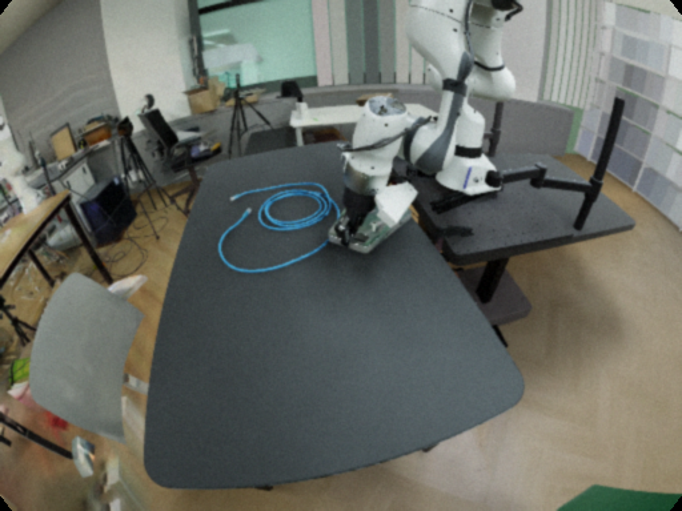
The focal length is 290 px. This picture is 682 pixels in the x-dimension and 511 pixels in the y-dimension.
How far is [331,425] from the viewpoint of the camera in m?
0.40

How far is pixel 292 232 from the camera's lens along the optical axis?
30.58 inches

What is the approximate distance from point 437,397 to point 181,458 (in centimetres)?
43.8

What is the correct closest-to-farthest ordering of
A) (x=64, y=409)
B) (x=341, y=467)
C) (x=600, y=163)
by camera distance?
(x=341, y=467), (x=64, y=409), (x=600, y=163)

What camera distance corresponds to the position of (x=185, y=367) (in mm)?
470

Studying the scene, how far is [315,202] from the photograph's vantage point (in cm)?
88.8

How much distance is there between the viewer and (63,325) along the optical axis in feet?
1.65

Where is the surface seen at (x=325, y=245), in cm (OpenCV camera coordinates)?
(-3.9, -2.5, 72.6)

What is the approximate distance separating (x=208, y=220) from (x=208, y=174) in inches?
16.03

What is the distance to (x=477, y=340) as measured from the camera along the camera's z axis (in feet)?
1.61

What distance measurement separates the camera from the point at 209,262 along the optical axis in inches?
27.51

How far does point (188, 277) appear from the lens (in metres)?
0.66

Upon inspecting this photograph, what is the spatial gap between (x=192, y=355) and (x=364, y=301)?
36.8 cm

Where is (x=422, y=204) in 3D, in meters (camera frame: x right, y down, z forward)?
(0.243, -0.152, 0.821)

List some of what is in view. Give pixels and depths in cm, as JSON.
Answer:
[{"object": "chair", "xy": [83, 349], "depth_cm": 53.4}]

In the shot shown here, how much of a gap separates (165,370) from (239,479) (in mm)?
263

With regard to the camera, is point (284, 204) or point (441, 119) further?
point (284, 204)

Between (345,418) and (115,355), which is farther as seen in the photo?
(115,355)
